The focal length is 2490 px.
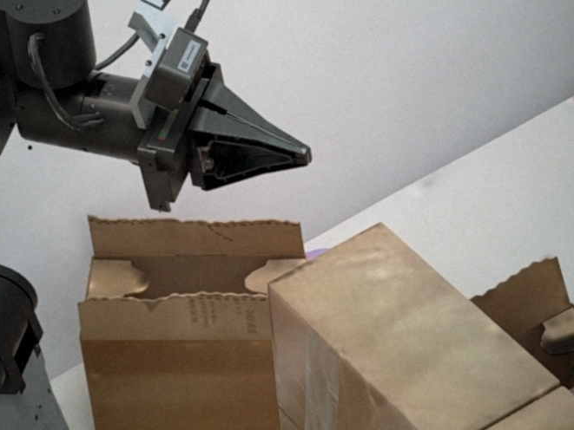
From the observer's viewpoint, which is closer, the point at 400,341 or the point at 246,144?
the point at 246,144

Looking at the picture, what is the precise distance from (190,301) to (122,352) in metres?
0.095

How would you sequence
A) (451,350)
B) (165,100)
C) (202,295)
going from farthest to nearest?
(202,295)
(451,350)
(165,100)

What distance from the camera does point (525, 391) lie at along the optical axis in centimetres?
178.7

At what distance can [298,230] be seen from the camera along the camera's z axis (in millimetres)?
2272

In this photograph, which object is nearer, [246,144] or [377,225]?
[246,144]

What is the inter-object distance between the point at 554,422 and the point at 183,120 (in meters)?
0.347

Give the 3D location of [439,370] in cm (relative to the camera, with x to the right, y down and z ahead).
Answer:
(11.1, 11.3, 180.6)

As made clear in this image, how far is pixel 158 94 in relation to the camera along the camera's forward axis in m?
1.633

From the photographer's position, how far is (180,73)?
161.5 centimetres

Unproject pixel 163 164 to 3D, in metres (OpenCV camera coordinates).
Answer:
(-0.082, -0.034, 1.663)

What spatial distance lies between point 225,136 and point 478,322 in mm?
277

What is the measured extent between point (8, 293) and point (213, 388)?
39.7cm

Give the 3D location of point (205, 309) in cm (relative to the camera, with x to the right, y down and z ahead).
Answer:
(-7.2, 8.4, 220.6)

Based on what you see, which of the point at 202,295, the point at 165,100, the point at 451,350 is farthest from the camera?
the point at 202,295

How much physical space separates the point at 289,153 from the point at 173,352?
60.0 cm

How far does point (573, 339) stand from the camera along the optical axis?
87.01 inches

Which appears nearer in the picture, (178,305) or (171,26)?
(171,26)

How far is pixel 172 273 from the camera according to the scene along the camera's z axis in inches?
91.69

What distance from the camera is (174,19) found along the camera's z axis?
1647mm

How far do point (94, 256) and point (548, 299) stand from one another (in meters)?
0.424

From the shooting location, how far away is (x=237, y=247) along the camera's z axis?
229.8 cm

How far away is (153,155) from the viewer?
1.657 meters
